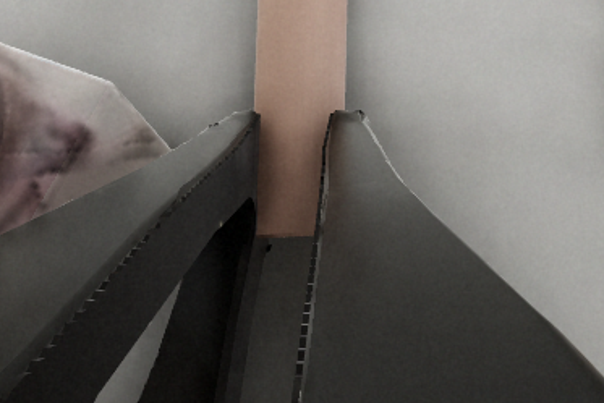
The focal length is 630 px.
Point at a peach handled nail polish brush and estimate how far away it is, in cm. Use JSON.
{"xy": [305, 81], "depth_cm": 9.3}
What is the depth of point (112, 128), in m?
0.08
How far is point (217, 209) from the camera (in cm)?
7.1
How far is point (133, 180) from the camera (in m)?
0.06
